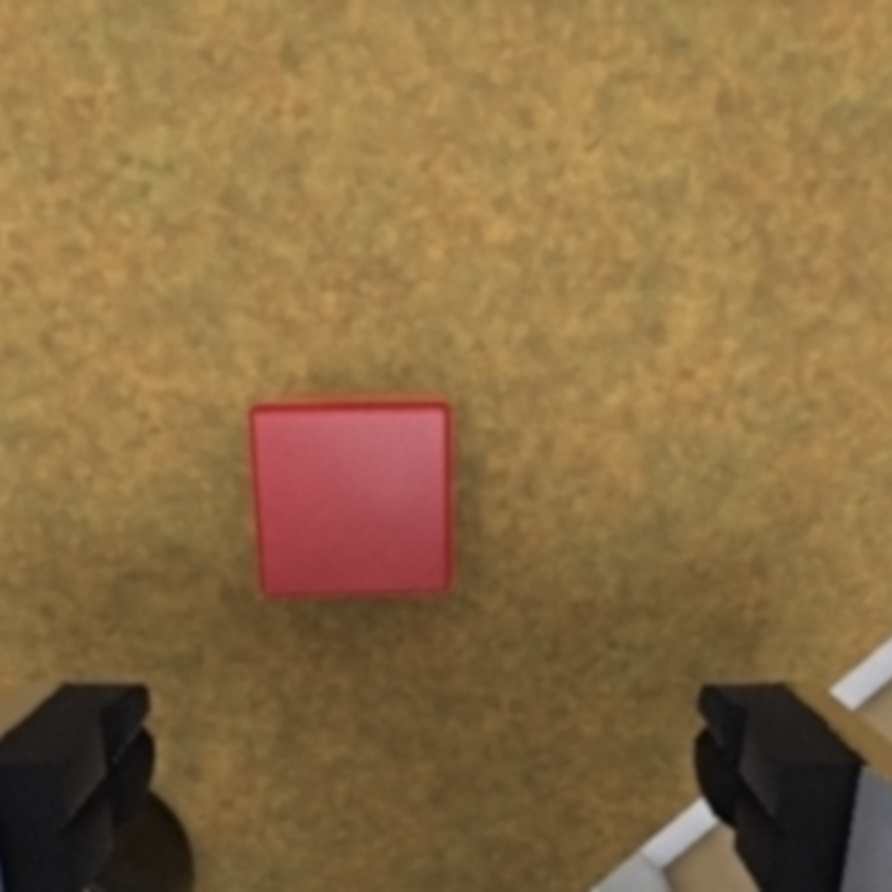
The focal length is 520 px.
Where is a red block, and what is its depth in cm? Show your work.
Pixel: (385, 519)
Edges: (350, 391), (350, 594)
Span in pixels = 594 - 391 = 203 px
Physical span: about 3.9 cm
Distance = focal length * physical span / span in pixels = 520 * 3.9 / 203 = 10.0 cm
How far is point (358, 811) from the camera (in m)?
0.144
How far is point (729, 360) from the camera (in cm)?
12.7
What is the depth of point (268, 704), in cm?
13.8
